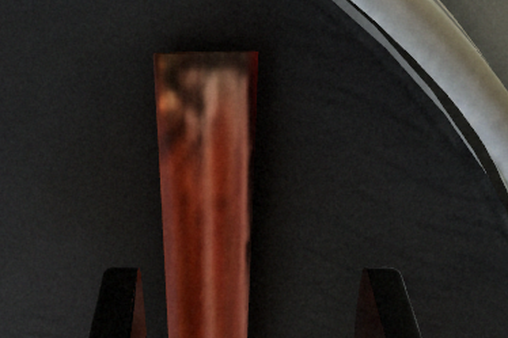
gripper advance to level with the reddish-brown stick at (203, 103) (cm): 2.9
the surface at (101, 7) observed depth (cm): 13.8
the surface at (101, 7) side relative to gripper (left/right): left
the reddish-brown stick at (203, 103) lateral offset from the fingertips (cm): left by 0.9
